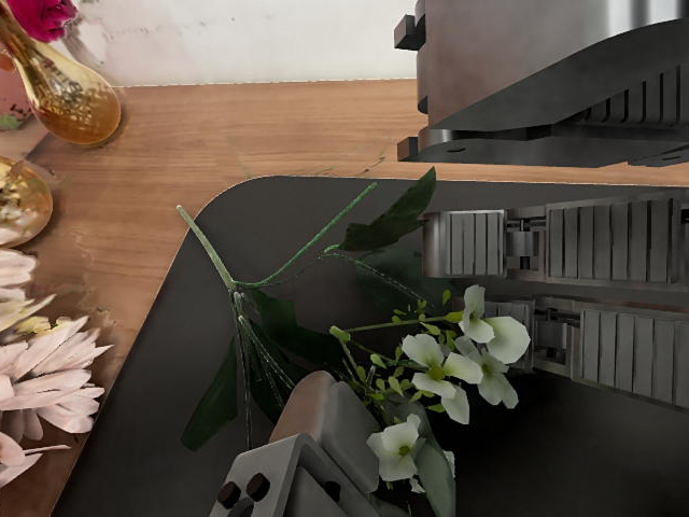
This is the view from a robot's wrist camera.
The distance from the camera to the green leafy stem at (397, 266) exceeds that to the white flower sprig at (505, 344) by 7.0 cm.
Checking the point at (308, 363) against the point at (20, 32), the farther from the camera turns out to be the point at (20, 32).
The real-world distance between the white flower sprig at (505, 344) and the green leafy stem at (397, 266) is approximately 7.6 cm.
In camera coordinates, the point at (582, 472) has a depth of 14.4 cm.
